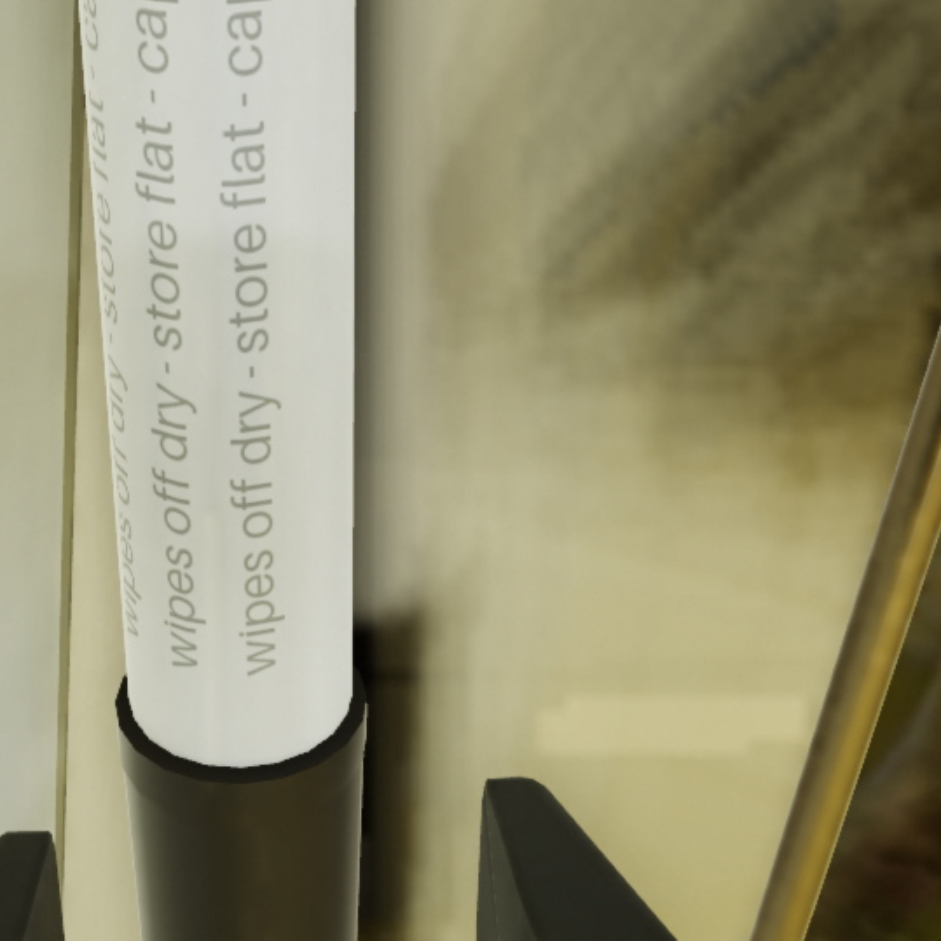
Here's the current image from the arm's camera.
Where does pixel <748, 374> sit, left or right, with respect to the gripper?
Right.
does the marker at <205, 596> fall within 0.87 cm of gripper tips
No.
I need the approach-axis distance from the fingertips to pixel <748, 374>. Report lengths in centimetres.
2.2 cm.
